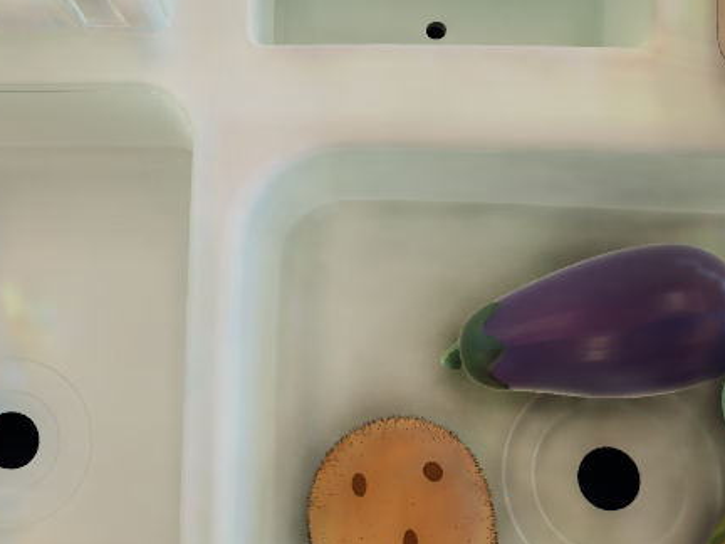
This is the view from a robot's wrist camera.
Question: Can you see whether the spot at pixel column 443, row 217 or the orange-brown spotted oval food at column 385, row 494 is farther from the camera?
Answer: The spot at pixel column 443, row 217.

Question: Estimate how far from the lens the purple eggplant at column 605, row 343 is. Give it in inches.
Answer: 8.2in.

Question: From the camera, how far is the spot at pixel column 52, row 432? Give it in inches.
Answer: 9.5in.

Question: is the spot at pixel column 450, row 91 behind the spot at pixel column 81, row 368 depth-wise
Return a boolean.
Answer: False

